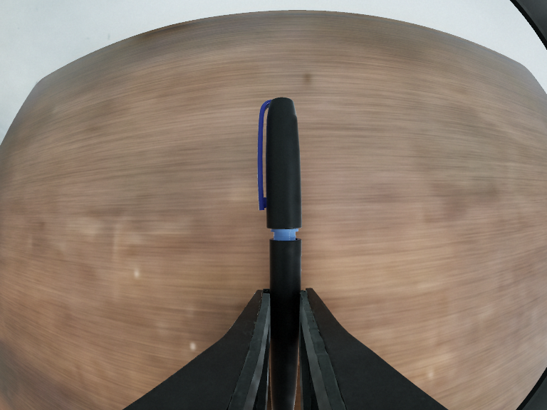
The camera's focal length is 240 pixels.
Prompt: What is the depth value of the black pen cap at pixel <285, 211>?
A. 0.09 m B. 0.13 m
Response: A

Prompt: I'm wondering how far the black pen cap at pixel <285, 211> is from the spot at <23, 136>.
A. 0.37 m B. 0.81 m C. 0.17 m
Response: A

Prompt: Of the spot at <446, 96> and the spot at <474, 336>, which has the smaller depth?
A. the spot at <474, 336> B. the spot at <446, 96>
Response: A

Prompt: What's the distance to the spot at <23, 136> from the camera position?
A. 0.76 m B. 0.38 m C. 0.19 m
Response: C

